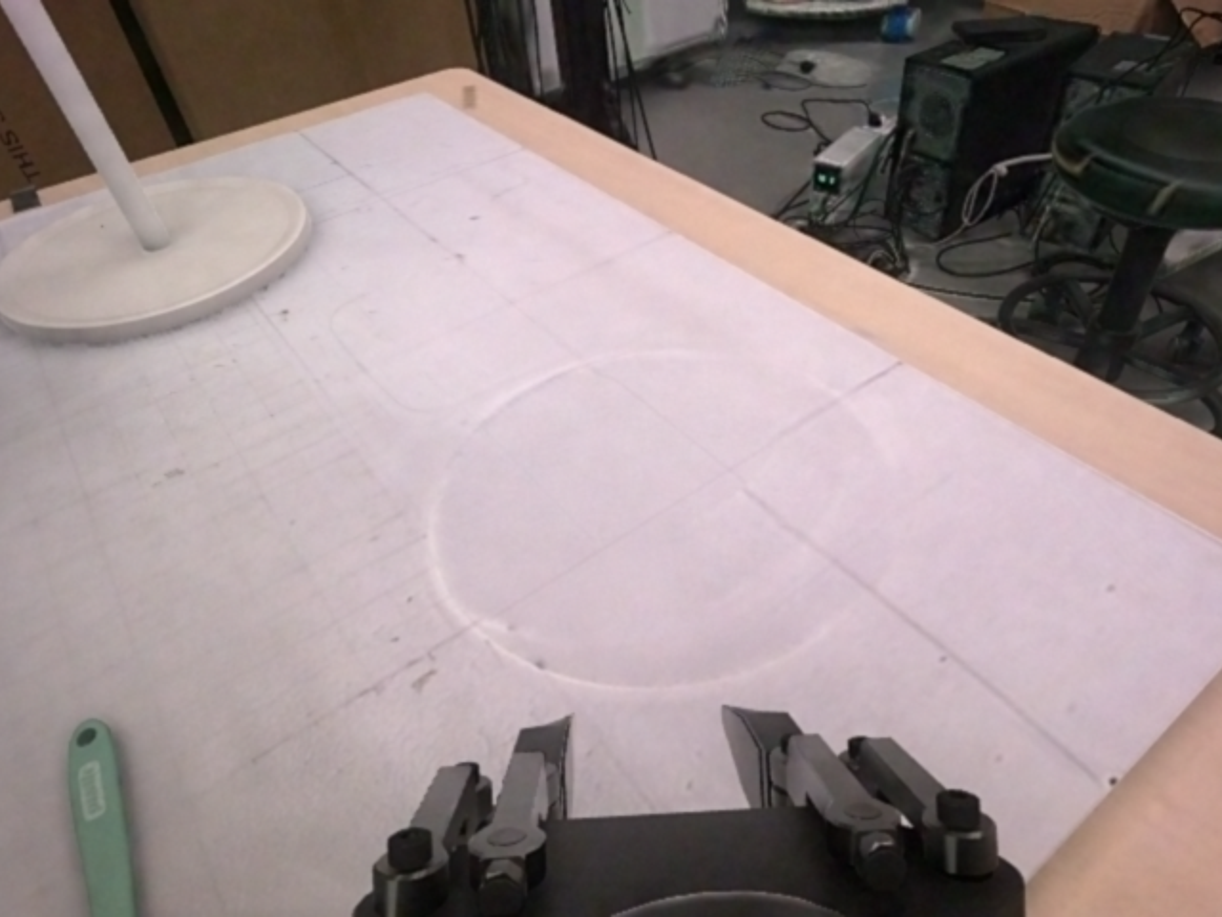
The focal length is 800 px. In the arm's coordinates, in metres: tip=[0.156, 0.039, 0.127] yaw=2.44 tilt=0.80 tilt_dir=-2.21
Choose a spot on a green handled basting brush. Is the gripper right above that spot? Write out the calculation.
Green handled basting brush: pixel (111, 843)
Going straight down, the gripper lands at: (661, 815)
Error right in the picture ≈ -0.184 m
Error up in the picture ≈ 0.007 m, ignoring height (the point only appears below the landing spot because of the viewpoint)
Picture right, in the arm's axes = (cos(yaw), sin(yaw)) = (cos(2.44), sin(2.44)) = (-0.764, 0.645)
Picture up, in the arm's axes = (-sin(yaw), cos(yaw)) = (-0.645, -0.764)
Move = error right * picture right + error up * picture up = -0.184 * (-0.764, 0.645) + 0.007 * (-0.645, -0.764) = (0.136, -0.124) m
New position = tip + move = (0.156, 0.039) + (0.136, -0.124) = (0.292, -0.085) m
Distance to move = sqrt(0.136^2 + (-0.124)^2) = 0.184 m
Lined up (within 0.02 m)? 0.184 >= 0.02, so no
